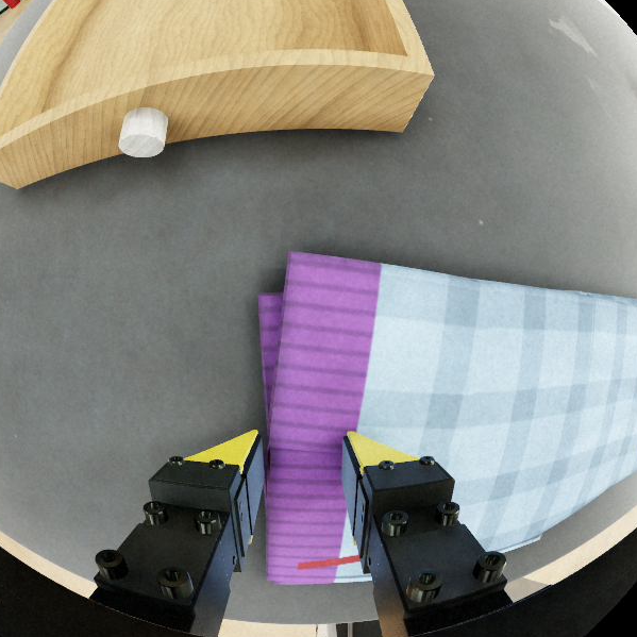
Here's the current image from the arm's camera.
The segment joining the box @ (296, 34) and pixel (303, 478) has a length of 0.201 m.
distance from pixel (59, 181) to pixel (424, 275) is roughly 0.177 m
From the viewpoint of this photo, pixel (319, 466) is 0.104 m away.
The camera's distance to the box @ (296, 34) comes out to 0.103 m.
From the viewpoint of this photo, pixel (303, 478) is 0.103 m away.
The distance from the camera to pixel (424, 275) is 0.102 m.
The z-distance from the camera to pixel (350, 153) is 0.110 m.
